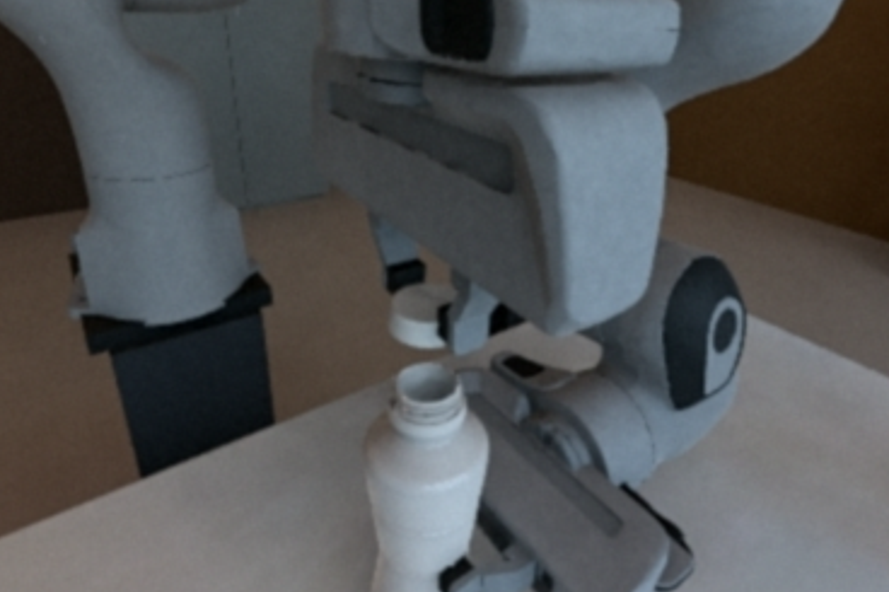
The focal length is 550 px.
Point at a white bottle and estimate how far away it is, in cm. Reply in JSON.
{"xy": [404, 443], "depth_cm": 27.4}
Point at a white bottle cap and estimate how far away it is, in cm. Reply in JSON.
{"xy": [419, 310], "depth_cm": 25.1}
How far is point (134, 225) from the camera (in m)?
0.501
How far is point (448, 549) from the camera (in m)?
0.289
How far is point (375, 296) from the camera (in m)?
2.094
